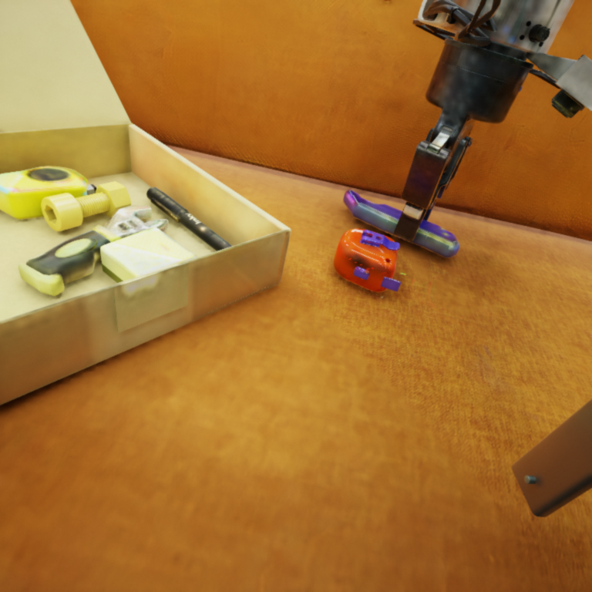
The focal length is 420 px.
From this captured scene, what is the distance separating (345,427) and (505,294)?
9.71 inches

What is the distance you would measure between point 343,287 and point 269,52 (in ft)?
1.12

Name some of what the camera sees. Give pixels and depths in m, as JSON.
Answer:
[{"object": "stubby wrench", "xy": [42, 277], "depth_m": 0.274}, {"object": "blue utility knife", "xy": [385, 214], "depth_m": 0.447}, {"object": "yellow toy bolt", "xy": [64, 216], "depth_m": 0.330}, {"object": "black capped marker", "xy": [156, 194], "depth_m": 0.397}]

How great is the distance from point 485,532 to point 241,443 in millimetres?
140

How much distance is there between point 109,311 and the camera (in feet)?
0.78

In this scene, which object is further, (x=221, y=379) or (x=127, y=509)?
(x=221, y=379)

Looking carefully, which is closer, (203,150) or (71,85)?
(71,85)

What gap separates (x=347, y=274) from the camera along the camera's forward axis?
1.185 feet

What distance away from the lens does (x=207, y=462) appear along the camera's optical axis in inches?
8.85

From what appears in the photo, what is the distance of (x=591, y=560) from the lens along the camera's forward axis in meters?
0.22

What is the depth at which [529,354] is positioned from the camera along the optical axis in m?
0.34

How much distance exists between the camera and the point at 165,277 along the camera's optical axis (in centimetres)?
25.0

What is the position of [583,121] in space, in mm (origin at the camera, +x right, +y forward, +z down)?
(354, 512, -215)

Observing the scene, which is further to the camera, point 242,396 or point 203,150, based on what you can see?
point 203,150

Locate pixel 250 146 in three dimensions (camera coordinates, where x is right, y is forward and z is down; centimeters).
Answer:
(-6.2, 57.2, -20.5)

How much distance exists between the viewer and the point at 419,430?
260 millimetres

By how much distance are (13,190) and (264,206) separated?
22.9 centimetres

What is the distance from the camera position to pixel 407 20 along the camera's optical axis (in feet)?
1.62
